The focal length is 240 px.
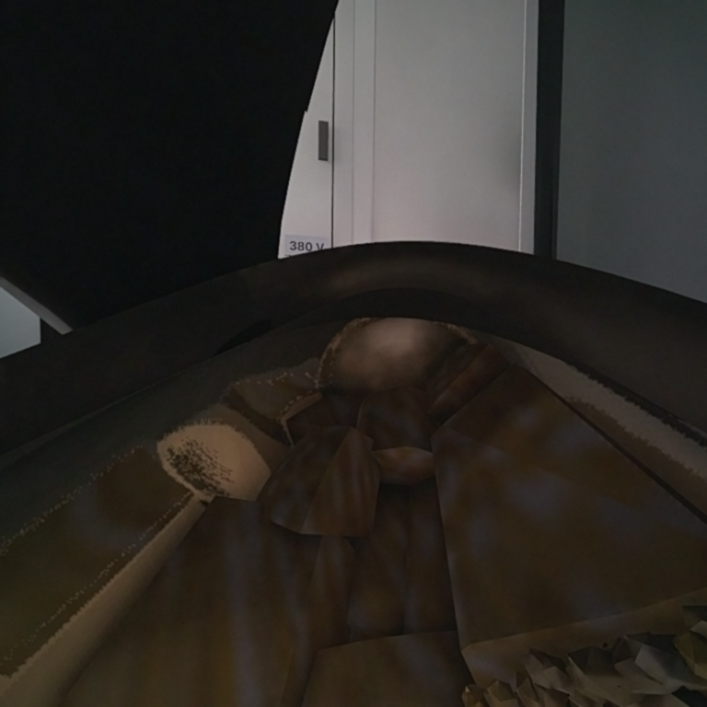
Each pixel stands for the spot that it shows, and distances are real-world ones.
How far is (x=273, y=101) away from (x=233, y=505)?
0.057 metres

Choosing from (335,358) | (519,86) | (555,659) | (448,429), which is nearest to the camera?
(555,659)

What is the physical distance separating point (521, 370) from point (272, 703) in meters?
0.045

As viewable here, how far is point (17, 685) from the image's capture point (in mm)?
22

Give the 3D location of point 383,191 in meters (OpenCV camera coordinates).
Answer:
(0.100, -0.544, 0.810)

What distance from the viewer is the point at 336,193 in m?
0.789

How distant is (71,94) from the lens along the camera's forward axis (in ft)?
0.051

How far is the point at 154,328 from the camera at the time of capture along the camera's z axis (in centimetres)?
2.1

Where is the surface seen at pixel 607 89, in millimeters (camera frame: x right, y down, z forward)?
(968, -1006, 922)

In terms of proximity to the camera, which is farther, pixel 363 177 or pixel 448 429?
pixel 363 177

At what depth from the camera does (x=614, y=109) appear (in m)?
0.928

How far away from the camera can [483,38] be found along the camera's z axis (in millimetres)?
850

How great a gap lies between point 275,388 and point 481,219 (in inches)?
41.35

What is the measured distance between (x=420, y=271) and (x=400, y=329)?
0.058 ft

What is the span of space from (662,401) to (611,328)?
1.1 centimetres

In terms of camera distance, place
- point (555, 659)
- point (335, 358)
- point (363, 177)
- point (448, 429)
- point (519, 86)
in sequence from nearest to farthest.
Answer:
point (555, 659) < point (448, 429) < point (335, 358) < point (363, 177) < point (519, 86)

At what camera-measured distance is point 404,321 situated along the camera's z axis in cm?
6.8

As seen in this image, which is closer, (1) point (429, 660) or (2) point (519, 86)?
(1) point (429, 660)

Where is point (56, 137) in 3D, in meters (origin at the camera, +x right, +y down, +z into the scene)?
(-0.020, -0.014, 0.016)

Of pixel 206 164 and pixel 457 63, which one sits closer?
pixel 206 164

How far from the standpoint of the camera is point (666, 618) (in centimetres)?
1.4

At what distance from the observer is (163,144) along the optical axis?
0.070 ft

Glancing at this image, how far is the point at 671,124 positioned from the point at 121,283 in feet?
6.036
